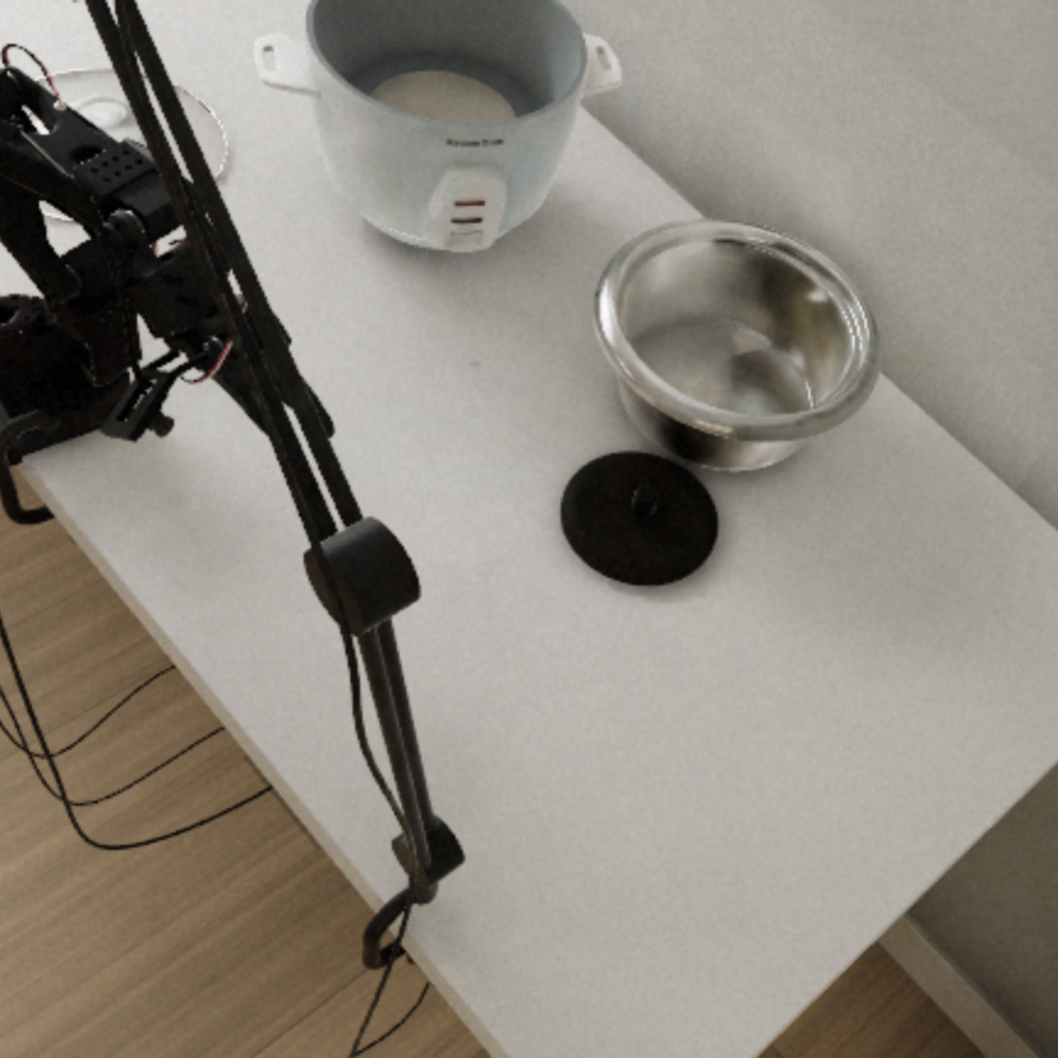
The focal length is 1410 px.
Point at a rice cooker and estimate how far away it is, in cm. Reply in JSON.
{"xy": [390, 128], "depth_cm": 104.4}
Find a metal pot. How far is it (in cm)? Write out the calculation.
Pixel: (745, 309)
Endpoints: (679, 220), (794, 450)
Size in the image = √((794 − 679)² + (450 − 220)²) = 257 px
Real size ≈ 20.8 cm
Depth = focal length × real size ÷ size in the image = 1410 × 20.8 ÷ 257 = 114.1 cm
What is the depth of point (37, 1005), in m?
1.467
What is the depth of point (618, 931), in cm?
89.3
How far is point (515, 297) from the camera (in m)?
1.187
